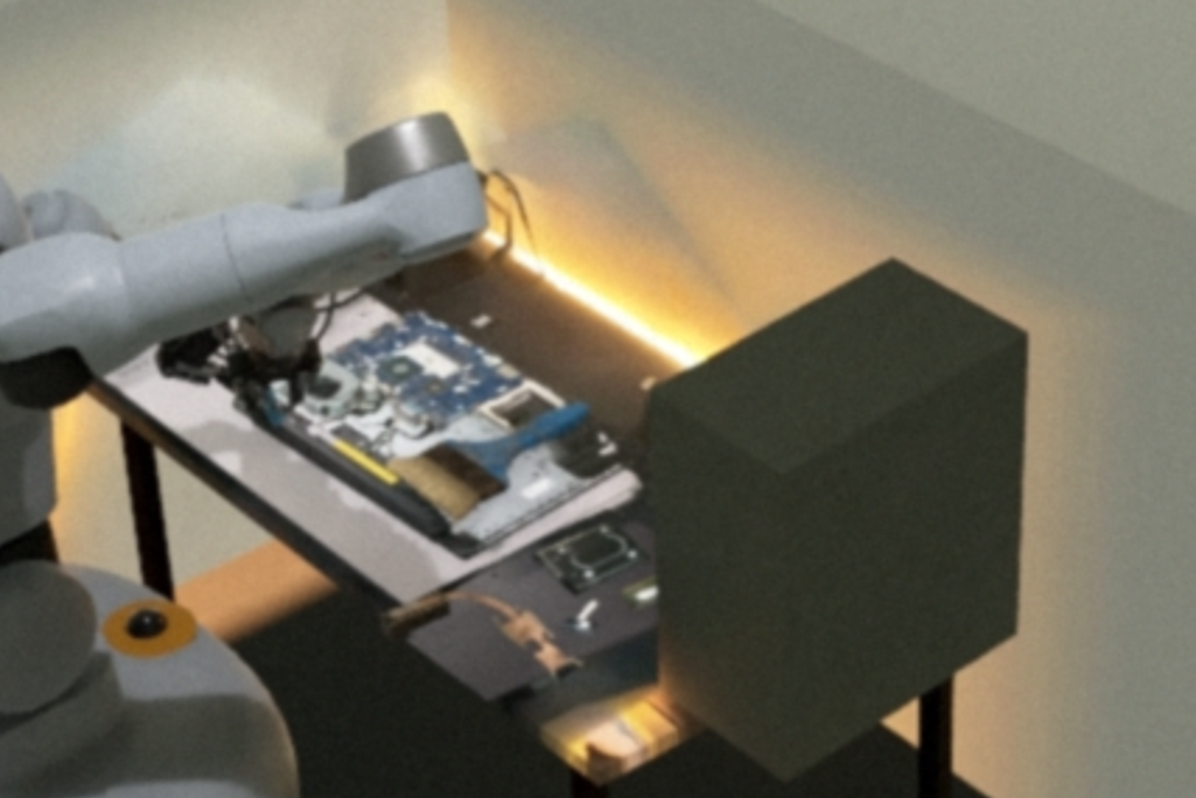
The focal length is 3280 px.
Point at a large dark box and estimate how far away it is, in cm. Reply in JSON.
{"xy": [788, 525], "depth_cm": 273.8}
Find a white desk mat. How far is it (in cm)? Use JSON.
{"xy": [371, 527], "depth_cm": 325.1}
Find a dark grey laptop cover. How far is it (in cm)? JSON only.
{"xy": [527, 578], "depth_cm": 315.3}
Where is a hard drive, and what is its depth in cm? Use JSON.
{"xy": [578, 555], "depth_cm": 316.7}
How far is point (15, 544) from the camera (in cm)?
300.7
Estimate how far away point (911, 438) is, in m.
2.803
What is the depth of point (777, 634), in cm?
280.4
